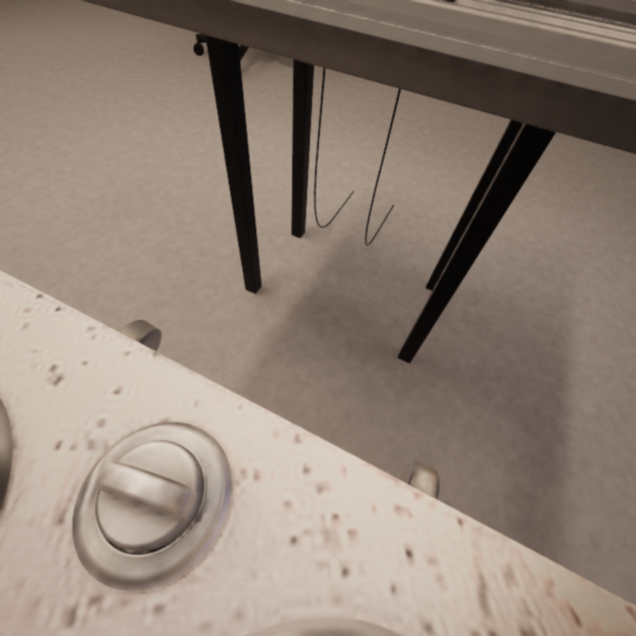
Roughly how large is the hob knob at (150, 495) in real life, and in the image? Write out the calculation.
Actual size ≈ 3.5 cm
Endpoints: (96, 495), (202, 495)
Size in the image = 202 − 96 = 106 px
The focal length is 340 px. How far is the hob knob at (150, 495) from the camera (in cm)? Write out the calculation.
Depth = focal length × actual size ÷ size in the image = 340 × 3.5 ÷ 106 = 11.2 cm
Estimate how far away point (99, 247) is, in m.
1.013
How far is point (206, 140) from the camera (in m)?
1.405
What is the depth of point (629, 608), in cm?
11.7
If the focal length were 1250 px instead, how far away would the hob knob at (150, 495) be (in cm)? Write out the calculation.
Depth = focal length × actual size ÷ size in the image = 1250 × 3.5 ÷ 106 = 41.3 cm
